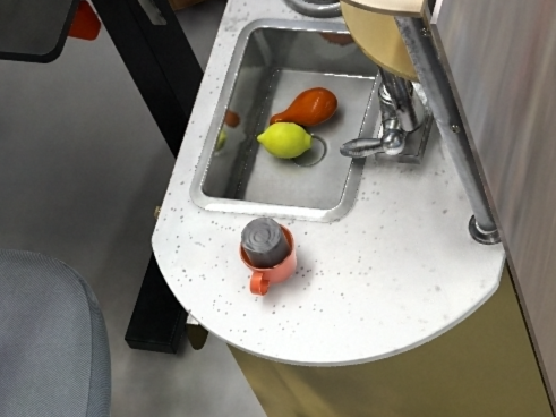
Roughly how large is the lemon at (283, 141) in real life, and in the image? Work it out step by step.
Actual span ≈ 4.5 cm
Opposite edges: (270, 154), (301, 126)
Span in the image = √((301 - 270)² + (154 - 126)²) = 42 px
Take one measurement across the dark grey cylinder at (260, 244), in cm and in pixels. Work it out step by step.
Actual span ≈ 4.3 cm
Opposite edges: (245, 252), (283, 233)
Span in the image = √((283 - 245)² + (252 - 233)²) = 42 px
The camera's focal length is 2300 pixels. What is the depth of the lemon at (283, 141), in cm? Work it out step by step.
Distance from the camera = focal length × actual span / span in the image = 2300 × 4.5 / 42 = 246.4 cm
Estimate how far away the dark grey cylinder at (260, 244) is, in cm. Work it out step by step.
Distance from the camera = focal length × actual span / span in the image = 2300 × 4.3 / 42 = 235.5 cm
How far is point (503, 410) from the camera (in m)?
2.702
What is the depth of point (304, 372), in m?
2.763
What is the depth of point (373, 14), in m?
2.237
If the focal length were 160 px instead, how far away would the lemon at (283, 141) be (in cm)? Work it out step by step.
Distance from the camera = focal length × actual span / span in the image = 160 × 4.5 / 42 = 17.1 cm
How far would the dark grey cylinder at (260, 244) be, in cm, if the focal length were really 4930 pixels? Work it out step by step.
Distance from the camera = focal length × actual span / span in the image = 4930 × 4.3 / 42 = 504.7 cm
